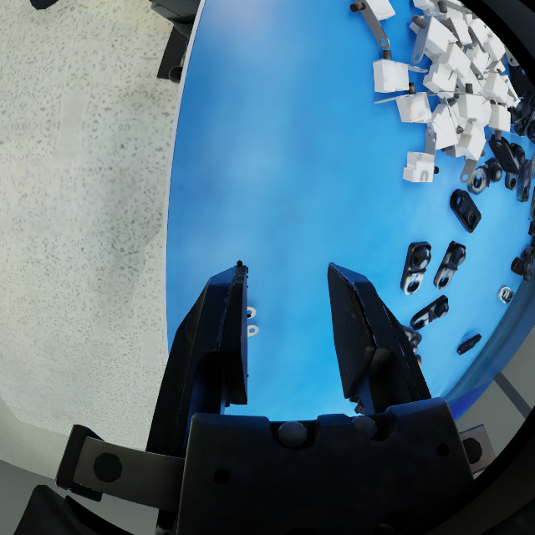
Relative to the gripper, the loose black housing near (412, 269) is on the right.
To grasp the point at (400, 78), the jaws have to slide right.
The loose black housing near (412, 269) lies ahead of the gripper tips, along the gripper axis, by 57 mm.
